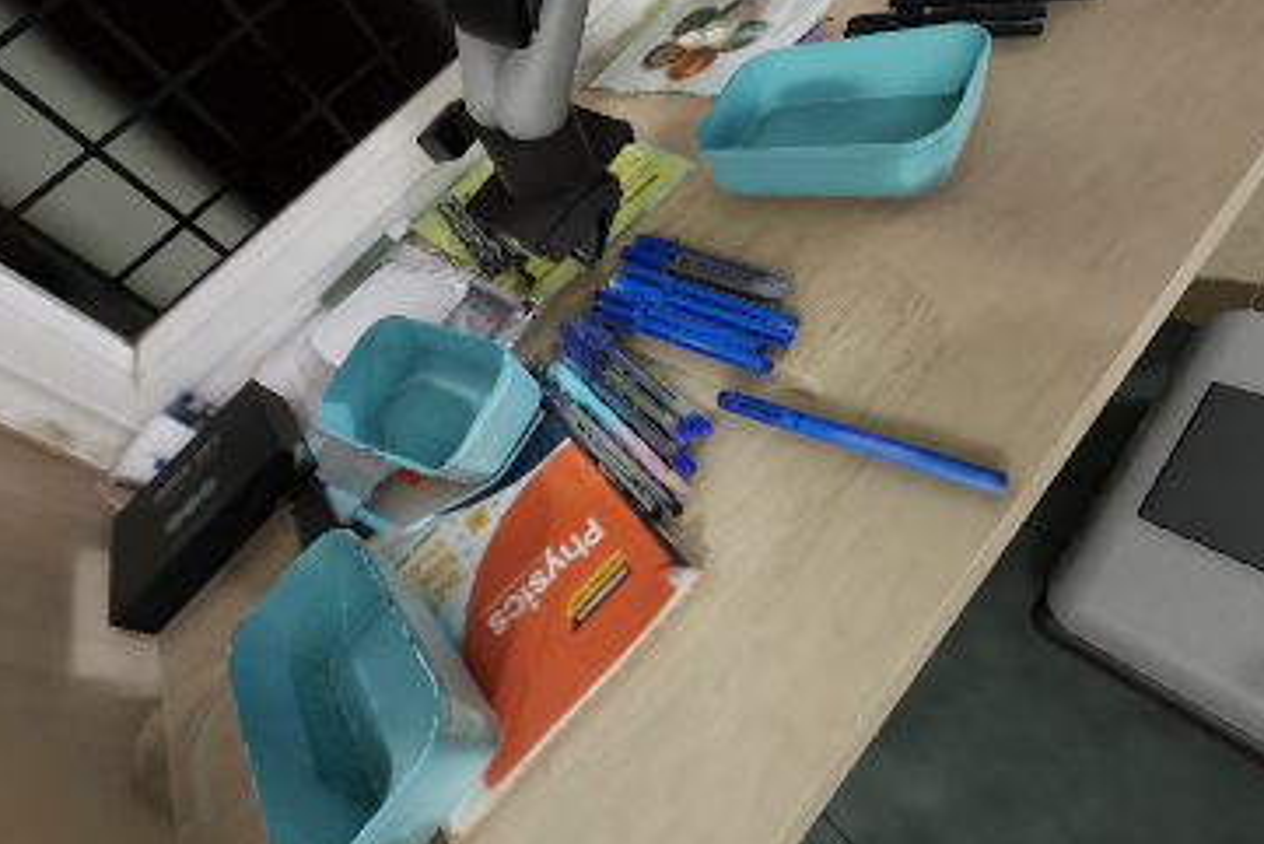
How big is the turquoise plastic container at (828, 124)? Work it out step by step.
Physical span ≈ 18.0 cm
Edge pixels: (711, 108), (979, 108)
Span in the image = 979 - 711 = 268 px
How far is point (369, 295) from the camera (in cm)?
61.3
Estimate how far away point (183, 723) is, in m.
0.399
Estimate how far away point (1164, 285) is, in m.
0.285
